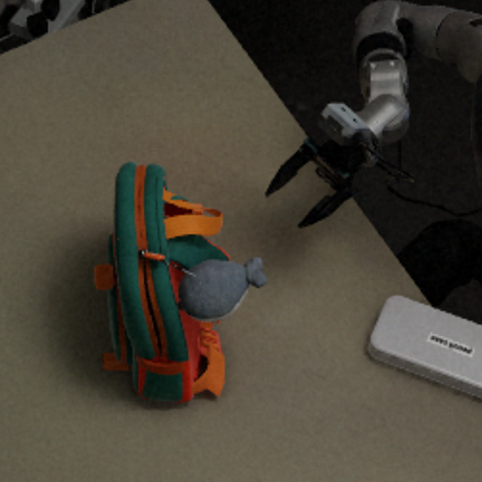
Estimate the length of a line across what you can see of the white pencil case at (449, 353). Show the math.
Actual size ≈ 9.0 cm
Edge pixels: (439, 382), (463, 319)
Size in pixels = √((463 − 439)² + (382 − 319)²) = 67 px
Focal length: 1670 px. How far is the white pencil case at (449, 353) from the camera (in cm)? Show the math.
Distance from the camera = focal length × actual size / size in pixels = 1670 × 9.0 / 67 = 224.3 cm
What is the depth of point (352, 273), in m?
2.232
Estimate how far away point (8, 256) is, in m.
2.248
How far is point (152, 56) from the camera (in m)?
2.410
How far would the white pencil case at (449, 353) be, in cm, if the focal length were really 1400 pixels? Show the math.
Distance from the camera = focal length × actual size / size in pixels = 1400 × 9.0 / 67 = 188.1 cm
